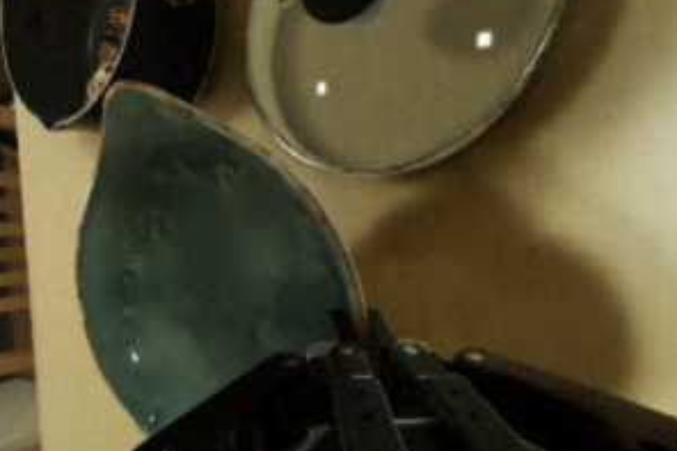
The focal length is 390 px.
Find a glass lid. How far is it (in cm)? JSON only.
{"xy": [433, 28], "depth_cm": 21.3}
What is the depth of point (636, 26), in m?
0.20
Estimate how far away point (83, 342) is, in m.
0.50
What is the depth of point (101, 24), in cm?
43.3
